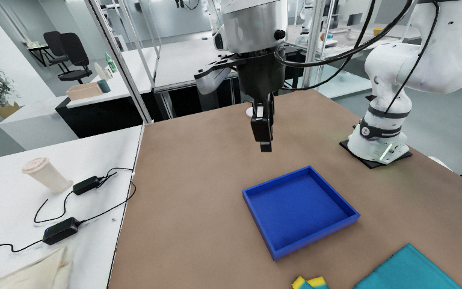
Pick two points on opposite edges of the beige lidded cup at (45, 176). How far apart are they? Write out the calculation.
True span ≈ 8.1 cm
Edge pixels: (41, 183), (52, 165)
Apparent span = √((52 − 41)² + (183 − 165)²) = 21 px
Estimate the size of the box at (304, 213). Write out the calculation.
True span ≈ 22.7 cm
Edge pixels: (286, 174), (317, 240)
Apparent span = √((317 − 286)² + (240 − 174)²) = 73 px
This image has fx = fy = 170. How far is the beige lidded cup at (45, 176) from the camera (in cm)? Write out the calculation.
Depth = focal length × true span ÷ apparent span = 170 × 8.1 ÷ 21 = 65.6 cm
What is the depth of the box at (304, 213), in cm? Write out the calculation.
Depth = focal length × true span ÷ apparent span = 170 × 22.7 ÷ 73 = 52.9 cm
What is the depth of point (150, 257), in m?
0.519
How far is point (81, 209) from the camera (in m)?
0.685
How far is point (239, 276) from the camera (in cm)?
46.3
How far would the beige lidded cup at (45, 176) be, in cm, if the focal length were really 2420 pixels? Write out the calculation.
Depth = focal length × true span ÷ apparent span = 2420 × 8.1 ÷ 21 = 933.4 cm
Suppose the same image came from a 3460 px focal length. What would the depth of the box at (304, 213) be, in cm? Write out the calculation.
Depth = focal length × true span ÷ apparent span = 3460 × 22.7 ÷ 73 = 1075.9 cm
